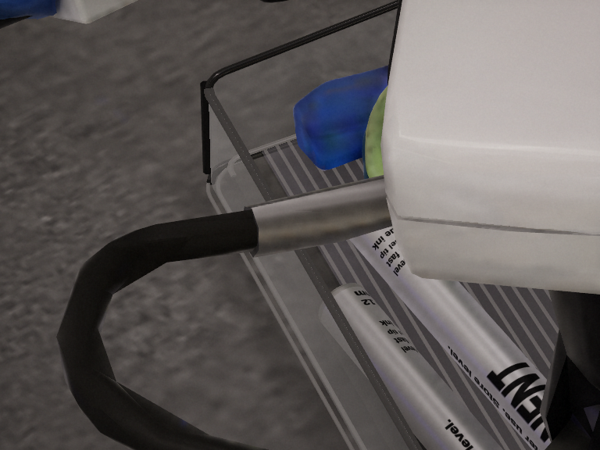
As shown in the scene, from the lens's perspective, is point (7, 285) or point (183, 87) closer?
point (7, 285)

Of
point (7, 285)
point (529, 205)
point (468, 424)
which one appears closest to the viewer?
point (529, 205)

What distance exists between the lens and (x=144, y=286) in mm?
546

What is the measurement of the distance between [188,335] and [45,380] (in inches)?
1.40

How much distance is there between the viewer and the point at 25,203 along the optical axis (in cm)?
56.6

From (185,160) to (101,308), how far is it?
1.037ft

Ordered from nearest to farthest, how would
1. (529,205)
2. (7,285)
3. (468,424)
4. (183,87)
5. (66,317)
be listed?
(529,205) < (66,317) < (468,424) < (7,285) < (183,87)

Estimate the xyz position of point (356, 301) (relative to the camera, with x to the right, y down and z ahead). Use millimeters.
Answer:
(13, 17, 511)

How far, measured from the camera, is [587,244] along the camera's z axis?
0.222 m

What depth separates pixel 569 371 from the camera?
323 mm

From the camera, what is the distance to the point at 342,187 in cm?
28.2

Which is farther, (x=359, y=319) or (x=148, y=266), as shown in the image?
(x=359, y=319)

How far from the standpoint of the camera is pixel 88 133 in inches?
22.86

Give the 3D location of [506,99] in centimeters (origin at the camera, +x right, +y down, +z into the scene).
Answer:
(2.1, -1.2, 22.4)

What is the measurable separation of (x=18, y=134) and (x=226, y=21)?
0.216 ft

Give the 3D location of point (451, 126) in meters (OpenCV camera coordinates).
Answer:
(0.015, -0.010, 0.224)

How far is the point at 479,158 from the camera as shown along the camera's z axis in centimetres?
22.2

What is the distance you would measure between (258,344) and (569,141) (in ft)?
1.040

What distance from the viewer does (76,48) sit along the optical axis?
601mm

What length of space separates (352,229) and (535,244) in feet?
0.198

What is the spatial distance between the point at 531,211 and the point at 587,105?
12mm

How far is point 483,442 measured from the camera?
483mm
